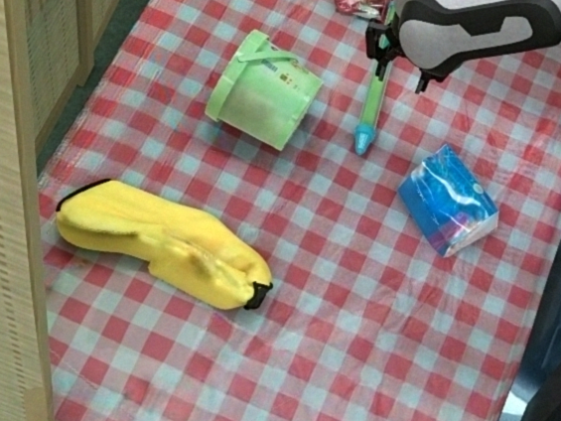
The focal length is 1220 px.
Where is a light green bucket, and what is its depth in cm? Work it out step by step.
Pixel: (275, 92)
Edge pixels: (242, 130), (289, 51)
Size in the image = sqrt((289 - 242)^2 + (130 - 51)^2) = 92 px
Physical size ≈ 13.1 cm
Distance from the camera = focal length * physical size / size in the image = 1220 * 13.1 / 92 = 173.7 cm
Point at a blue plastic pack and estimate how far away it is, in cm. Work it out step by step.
Pixel: (433, 206)
Edge pixels: (421, 162), (474, 242)
Size in the image = sqrt((474 - 421)^2 + (242 - 162)^2) = 96 px
Physical size ≈ 14.1 cm
Distance from the camera = focal length * physical size / size in the image = 1220 * 14.1 / 96 = 179.2 cm
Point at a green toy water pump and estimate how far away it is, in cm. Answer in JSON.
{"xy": [370, 110], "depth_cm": 184.9}
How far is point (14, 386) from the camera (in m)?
1.35
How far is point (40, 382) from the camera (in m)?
1.32
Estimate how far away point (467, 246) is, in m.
1.80
